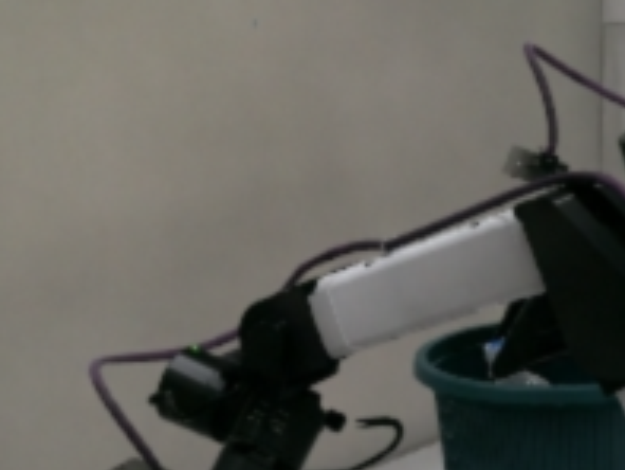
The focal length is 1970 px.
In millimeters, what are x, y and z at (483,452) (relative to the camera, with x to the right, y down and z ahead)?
(131, 166, 1506)

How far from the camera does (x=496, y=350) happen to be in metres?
1.521

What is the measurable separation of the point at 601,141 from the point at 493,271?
1.145m

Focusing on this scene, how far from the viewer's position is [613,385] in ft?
3.973

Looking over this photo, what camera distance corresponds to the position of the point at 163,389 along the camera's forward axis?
55.01 inches

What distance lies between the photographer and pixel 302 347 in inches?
52.15

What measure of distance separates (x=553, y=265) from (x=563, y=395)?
27.0 centimetres

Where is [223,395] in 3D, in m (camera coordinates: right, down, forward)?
(-0.060, 0.108, 1.327)

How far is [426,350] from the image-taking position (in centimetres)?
158.4

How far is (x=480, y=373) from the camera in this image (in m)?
1.648

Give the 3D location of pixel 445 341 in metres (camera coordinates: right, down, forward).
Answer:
(0.110, 0.088, 1.623)

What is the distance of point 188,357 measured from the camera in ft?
4.605

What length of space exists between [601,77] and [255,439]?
1110 millimetres

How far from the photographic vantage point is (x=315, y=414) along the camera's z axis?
1369mm

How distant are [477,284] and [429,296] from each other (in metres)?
0.037

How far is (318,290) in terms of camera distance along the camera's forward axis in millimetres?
1313
